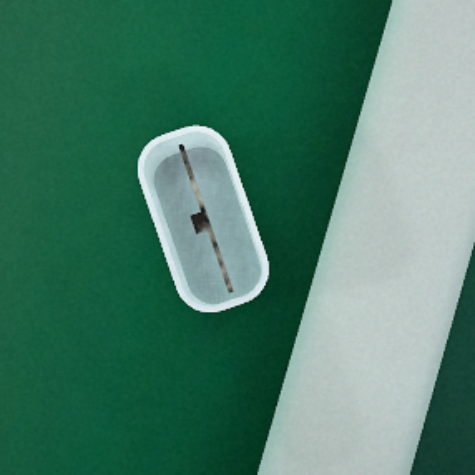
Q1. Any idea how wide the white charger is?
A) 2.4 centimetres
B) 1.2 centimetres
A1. A) 2.4 centimetres

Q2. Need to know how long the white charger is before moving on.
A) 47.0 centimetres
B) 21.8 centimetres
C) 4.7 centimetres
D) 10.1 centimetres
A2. C) 4.7 centimetres

